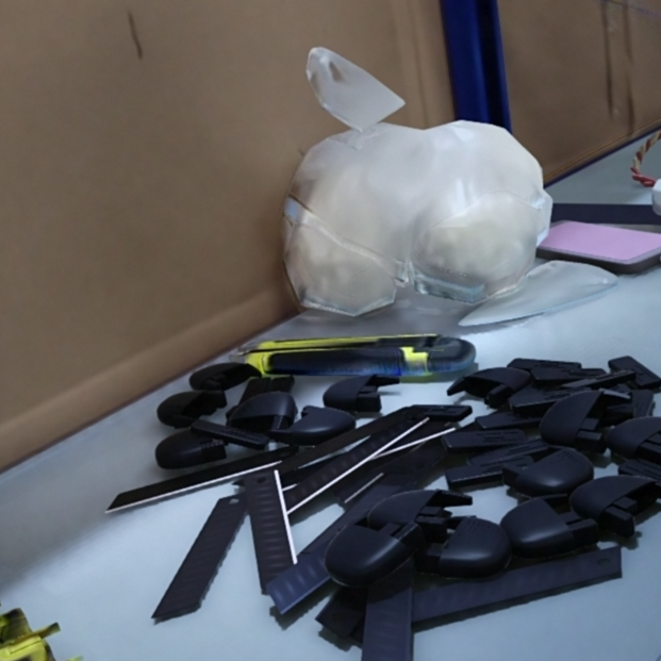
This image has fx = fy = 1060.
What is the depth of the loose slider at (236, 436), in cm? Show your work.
Real span ≈ 4.3 cm
Opposite edges: (190, 425), (269, 444)
Span in the image = √((269 - 190)² + (444 - 425)²) = 81 px
Depth = focal length · real span / span in the image = 1060 · 4.3 / 81 = 56.3 cm
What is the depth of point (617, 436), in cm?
48.7
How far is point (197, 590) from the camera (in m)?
0.44
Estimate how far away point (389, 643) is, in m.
0.38
